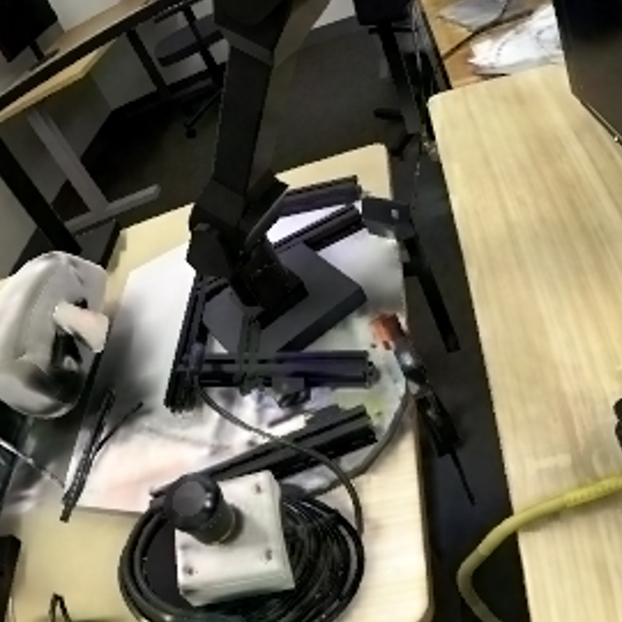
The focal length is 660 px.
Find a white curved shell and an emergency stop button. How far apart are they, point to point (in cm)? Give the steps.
White curved shell: at (54, 289), depth: about 65.9 cm
Emergency stop button: at (254, 558), depth: about 42.0 cm
Difference across the image: about 34.2 cm
Depth difference = 65.9 - 42.0 = 23.9 cm
Straight-line distance = sqrt(difference across the image^2 + depth difference^2) = sqrt(34.2^2 + 23.9^2) = 41.7 cm
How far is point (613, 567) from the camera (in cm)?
40.7
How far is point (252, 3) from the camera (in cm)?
33.0
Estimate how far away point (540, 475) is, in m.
0.471
